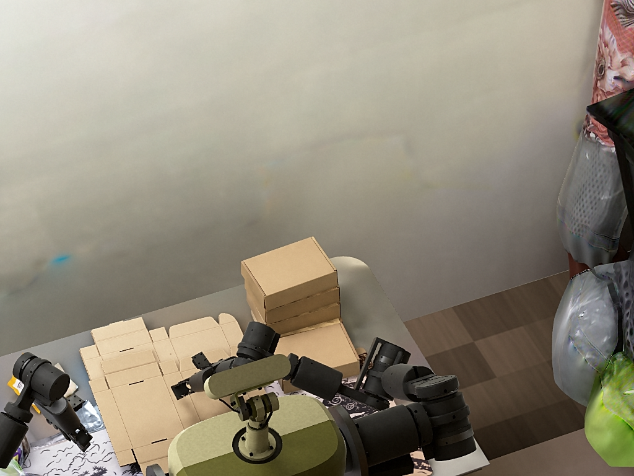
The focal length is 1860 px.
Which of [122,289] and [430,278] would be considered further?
[430,278]

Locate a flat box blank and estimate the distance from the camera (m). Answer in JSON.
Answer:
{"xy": [117, 332], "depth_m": 4.286}

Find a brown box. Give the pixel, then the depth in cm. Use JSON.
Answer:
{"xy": [303, 280], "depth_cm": 422.0}

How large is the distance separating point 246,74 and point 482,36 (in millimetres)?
639

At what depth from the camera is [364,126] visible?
15.449 feet

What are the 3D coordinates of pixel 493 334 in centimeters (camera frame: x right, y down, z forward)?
(50.3, 27.5, 530.6)

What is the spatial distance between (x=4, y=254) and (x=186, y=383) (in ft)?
2.265

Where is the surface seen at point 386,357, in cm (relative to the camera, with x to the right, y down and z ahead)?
(14.4, 24.7, 385.0)

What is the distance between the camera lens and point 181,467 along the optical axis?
3.346 m

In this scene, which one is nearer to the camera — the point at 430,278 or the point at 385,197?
the point at 385,197

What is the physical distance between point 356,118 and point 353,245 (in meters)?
0.462

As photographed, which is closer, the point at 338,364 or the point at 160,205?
the point at 338,364

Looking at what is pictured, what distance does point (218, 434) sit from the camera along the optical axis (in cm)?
339.9

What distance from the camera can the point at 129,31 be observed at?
4181 mm

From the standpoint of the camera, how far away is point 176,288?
4836mm

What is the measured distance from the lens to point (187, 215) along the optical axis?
4.666 meters

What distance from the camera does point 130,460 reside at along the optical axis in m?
4.022

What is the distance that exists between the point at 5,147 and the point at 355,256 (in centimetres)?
115.8

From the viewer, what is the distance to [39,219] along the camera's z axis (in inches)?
175.81
